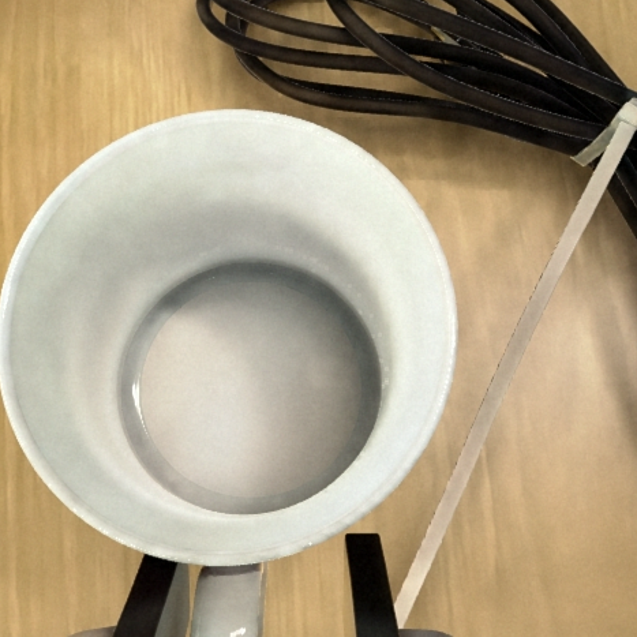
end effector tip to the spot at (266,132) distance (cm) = 9.6
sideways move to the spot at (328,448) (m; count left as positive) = -0.016
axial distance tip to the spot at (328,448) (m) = 0.068
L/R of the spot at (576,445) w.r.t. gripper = right
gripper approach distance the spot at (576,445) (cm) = 7.5
